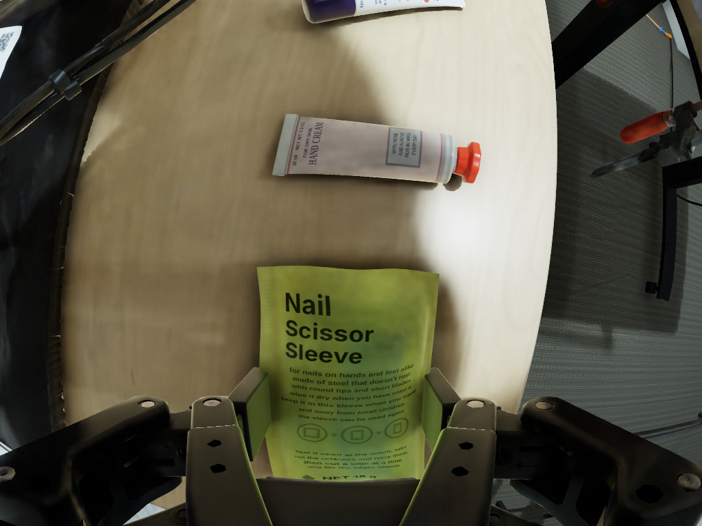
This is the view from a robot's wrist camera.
How far off is the pink tube at 296,147 from whoever took this picture? I need it in cm. Leave out the unit. 13.0
What distance is the spot at 315,456 from the camera at? I need it in cm. Leave out the unit. 11.2
Camera distance of the spot at 443,387? I need it in cm. Leave out the unit. 10.3
20 cm — is the spot at 405,16 closer than that to the camera? Yes.
Next, the distance between the pink tube at 296,147 and the spot at 14,126. I need it in cm. Leave out the unit. 11.1
Need to know the nearer one: the spot at 14,126 or the spot at 543,161. spot at 14,126
